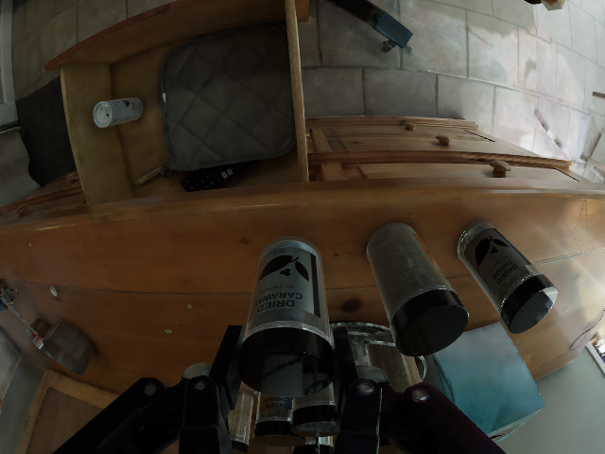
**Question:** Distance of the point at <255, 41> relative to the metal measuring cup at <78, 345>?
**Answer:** 509mm.

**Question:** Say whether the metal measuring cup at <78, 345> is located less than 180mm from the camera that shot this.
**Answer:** No.

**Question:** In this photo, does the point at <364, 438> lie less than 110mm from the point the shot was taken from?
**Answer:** Yes.

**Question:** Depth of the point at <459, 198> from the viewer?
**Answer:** 185mm.

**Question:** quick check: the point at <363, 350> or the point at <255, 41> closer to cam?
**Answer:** The point at <363, 350>.

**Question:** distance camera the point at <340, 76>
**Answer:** 885mm.

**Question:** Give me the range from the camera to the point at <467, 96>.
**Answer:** 894mm.

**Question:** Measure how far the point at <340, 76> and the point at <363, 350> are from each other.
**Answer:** 934mm.

